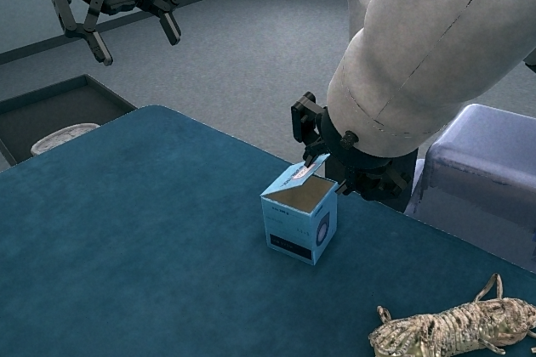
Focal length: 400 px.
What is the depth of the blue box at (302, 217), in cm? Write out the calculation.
Physical span ≈ 12.5 cm
Edges: (294, 164), (310, 264)
Span in the image = sqrt((310 - 294)^2 + (264 - 164)^2) = 101 px
Depth = focal length * physical span / span in the image = 400 * 12.5 / 101 = 49.5 cm
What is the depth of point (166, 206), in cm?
60.9
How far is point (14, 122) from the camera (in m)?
1.036
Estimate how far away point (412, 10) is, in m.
0.189
